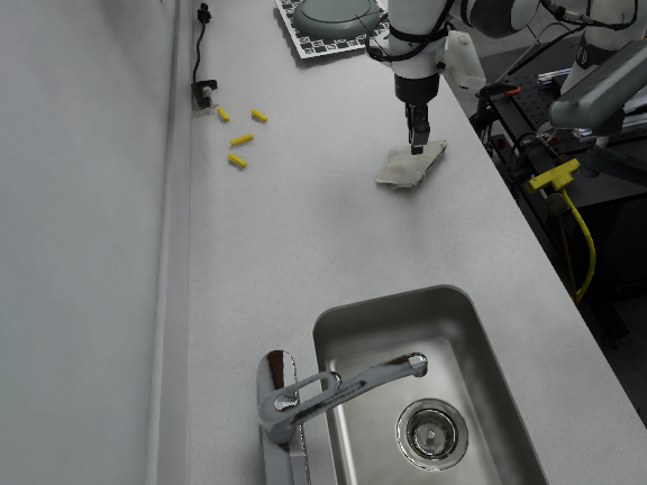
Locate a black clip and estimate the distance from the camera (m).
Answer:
(202, 15), 1.480 m

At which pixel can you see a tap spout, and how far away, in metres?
(410, 364), 0.591 metres

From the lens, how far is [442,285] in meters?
0.829

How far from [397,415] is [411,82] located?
1.833 feet

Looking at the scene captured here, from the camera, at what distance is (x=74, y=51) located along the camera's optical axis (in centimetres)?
65.2

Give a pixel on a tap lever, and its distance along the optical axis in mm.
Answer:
(285, 403), 627 mm

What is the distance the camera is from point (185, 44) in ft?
4.417

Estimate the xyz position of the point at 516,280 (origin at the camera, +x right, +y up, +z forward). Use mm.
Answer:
(320, -62, 814)

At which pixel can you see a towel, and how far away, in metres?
(411,174), 0.973 metres

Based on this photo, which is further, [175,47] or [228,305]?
[175,47]

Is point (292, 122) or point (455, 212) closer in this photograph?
point (455, 212)

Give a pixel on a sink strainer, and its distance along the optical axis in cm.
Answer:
(436, 431), 85.0 cm

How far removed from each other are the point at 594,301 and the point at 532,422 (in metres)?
1.102

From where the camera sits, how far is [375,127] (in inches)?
43.48

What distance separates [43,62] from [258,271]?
18.31 inches

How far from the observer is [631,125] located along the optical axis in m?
1.074

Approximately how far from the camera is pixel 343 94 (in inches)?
47.10

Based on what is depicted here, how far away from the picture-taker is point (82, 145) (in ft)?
2.023

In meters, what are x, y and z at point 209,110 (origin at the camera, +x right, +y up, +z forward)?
(-0.282, 0.327, 1.226)

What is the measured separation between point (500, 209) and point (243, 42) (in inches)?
35.82

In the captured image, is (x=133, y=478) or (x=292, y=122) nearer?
(x=133, y=478)

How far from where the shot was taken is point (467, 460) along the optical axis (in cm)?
78.8
